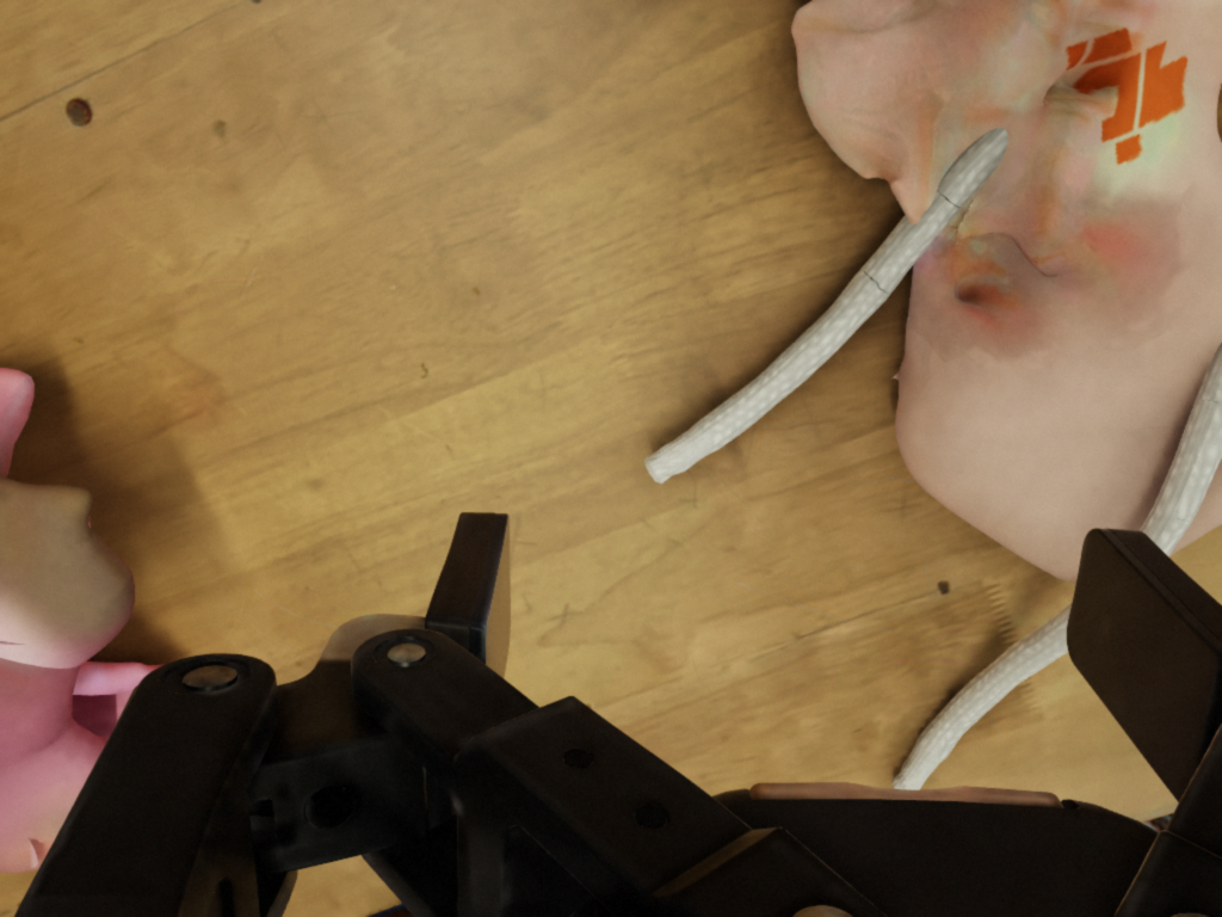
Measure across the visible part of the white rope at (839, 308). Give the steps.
Physical size ≈ 16.2 cm
Edge pixels: (659, 483), (1005, 149)
Apparent size = √((1005 - 659)² + (483 - 149)²) = 481 px
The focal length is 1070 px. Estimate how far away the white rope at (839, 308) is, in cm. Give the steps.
Depth = focal length × physical size / apparent size = 1070 × 16.2 / 481 = 36.0 cm
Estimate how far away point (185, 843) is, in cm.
8.7
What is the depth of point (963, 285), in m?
0.378
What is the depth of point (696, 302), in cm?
39.5
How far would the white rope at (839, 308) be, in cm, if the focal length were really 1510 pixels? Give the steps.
Depth = focal length × physical size / apparent size = 1510 × 16.2 / 481 = 50.9 cm
